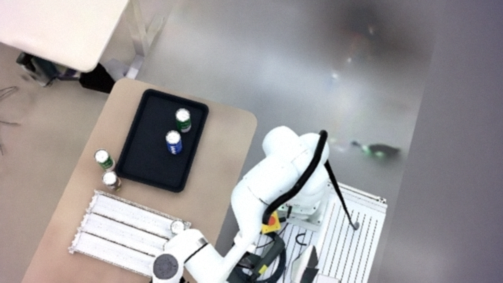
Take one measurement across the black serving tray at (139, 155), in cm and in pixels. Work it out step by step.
True span ≈ 37.7 cm
Edge pixels: (147, 184), (176, 96)
Span in pixels = √((176 − 147)² + (184 − 96)²) = 93 px
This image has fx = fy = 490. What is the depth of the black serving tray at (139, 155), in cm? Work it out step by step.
Distance from the camera = focal length × true span / span in pixels = 490 × 37.7 / 93 = 198.6 cm
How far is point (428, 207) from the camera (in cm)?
289.2
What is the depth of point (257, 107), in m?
2.99
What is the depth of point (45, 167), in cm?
276.9
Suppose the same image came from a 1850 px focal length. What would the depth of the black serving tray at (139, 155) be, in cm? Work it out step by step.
Distance from the camera = focal length × true span / span in pixels = 1850 × 37.7 / 93 = 749.9 cm
